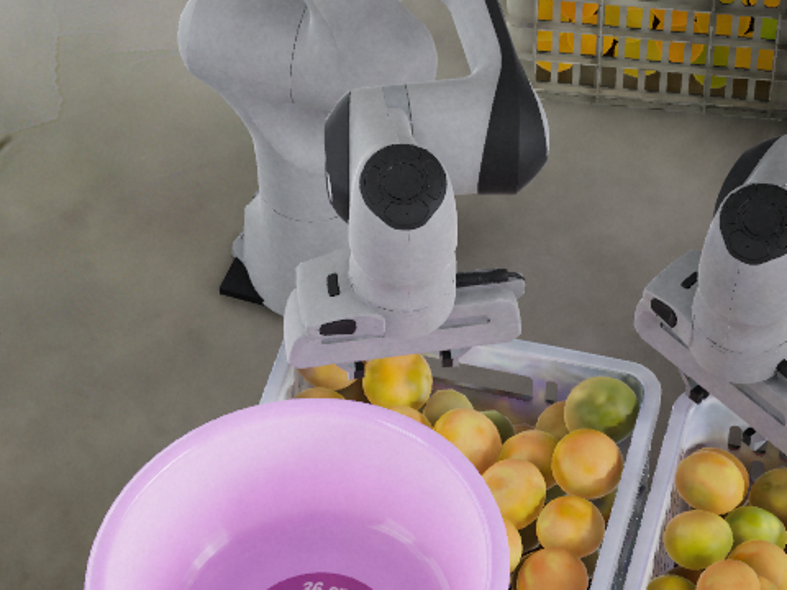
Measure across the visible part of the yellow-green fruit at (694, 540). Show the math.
True size ≈ 6.1 cm
Edges: (664, 540), (732, 540)
Apparent size = 732 − 664 = 68 px
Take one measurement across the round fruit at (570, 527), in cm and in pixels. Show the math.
True size ≈ 5.1 cm
Edges: (565, 548), (580, 496)
Apparent size = √((580 − 565)² + (548 − 496)²) = 54 px
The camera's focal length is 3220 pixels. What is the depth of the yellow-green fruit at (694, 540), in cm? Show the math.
Depth = focal length × true size ÷ apparent size = 3220 × 6.1 ÷ 68 = 288.9 cm
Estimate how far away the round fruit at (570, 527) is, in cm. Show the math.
Depth = focal length × true size ÷ apparent size = 3220 × 5.1 ÷ 54 = 304.1 cm
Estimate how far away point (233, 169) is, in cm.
349.5
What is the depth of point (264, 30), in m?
3.090
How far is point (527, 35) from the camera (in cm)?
348.0
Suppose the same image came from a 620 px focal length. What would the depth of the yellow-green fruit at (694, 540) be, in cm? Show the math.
Depth = focal length × true size ÷ apparent size = 620 × 6.1 ÷ 68 = 55.6 cm
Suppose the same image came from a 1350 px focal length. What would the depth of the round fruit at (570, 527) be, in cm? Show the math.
Depth = focal length × true size ÷ apparent size = 1350 × 5.1 ÷ 54 = 127.5 cm
